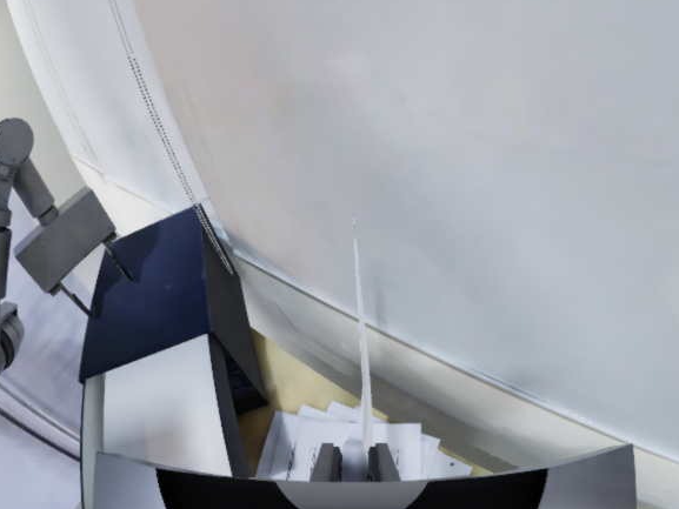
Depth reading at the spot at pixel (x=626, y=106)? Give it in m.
0.153 metres
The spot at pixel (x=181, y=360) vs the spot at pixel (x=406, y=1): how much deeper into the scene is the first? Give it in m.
0.299 metres
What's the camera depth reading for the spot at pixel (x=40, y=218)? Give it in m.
0.401 metres
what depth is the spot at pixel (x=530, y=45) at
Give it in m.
0.172 metres
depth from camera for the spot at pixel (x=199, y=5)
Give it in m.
0.319 metres
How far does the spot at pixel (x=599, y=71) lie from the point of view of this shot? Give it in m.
0.152 metres
